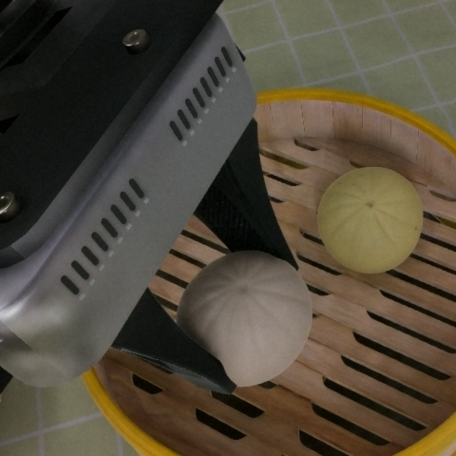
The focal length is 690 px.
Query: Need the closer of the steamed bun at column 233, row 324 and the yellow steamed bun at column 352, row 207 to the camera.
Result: The steamed bun.
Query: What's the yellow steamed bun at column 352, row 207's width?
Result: Around 53 millimetres.
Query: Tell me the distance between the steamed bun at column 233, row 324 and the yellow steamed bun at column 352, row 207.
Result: Around 118 millimetres.
